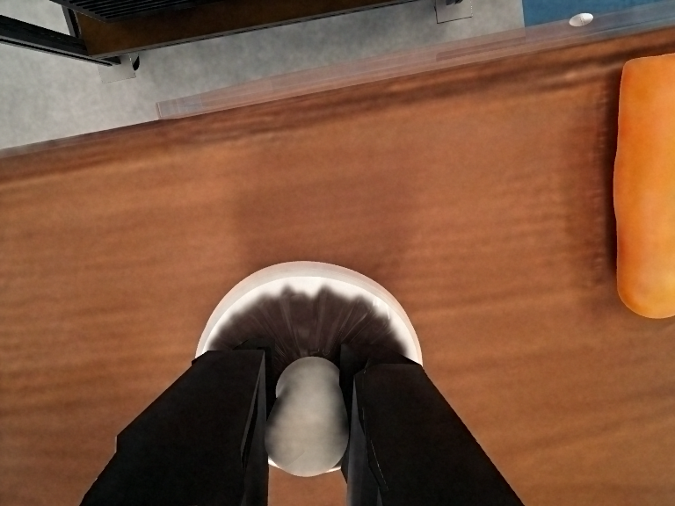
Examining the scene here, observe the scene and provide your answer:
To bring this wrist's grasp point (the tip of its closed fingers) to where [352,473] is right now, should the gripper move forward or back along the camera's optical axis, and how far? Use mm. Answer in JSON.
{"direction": "back", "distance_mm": 18}

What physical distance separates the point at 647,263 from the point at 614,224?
1.8 centimetres

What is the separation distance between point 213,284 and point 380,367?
63 mm

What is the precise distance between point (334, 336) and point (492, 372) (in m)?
0.067

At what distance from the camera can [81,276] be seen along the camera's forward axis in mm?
120

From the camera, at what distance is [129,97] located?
0.725 meters

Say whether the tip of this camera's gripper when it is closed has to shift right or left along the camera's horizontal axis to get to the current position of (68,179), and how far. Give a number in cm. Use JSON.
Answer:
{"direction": "left", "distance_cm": 6.1}

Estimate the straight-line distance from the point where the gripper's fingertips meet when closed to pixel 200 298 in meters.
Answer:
0.051

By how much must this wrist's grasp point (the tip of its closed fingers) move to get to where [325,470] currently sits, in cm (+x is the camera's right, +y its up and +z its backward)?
(0.3, -0.8, 1.3)

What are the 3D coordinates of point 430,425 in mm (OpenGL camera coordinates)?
(12, -22, -58)

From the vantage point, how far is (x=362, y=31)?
2.295 ft

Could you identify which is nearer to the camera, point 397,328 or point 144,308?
point 397,328

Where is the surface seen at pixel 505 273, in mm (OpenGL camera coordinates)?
(44, -5, -121)

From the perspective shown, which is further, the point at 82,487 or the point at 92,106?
the point at 92,106

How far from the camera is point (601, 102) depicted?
0.355ft

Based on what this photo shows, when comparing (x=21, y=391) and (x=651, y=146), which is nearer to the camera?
(x=651, y=146)

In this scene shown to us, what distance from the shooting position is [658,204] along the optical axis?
0.094m

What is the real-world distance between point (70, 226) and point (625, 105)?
132 millimetres

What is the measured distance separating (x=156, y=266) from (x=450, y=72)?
0.289 ft

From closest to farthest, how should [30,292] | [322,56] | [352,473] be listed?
[352,473], [30,292], [322,56]

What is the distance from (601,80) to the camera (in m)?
0.107

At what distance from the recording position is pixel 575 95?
108mm

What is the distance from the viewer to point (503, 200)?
115 mm

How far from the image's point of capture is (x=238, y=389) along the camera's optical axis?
62 millimetres

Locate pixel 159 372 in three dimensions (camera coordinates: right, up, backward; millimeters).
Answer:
(-50, -34, -128)

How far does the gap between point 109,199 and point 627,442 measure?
0.161 metres

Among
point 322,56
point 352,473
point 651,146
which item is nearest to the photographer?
point 352,473
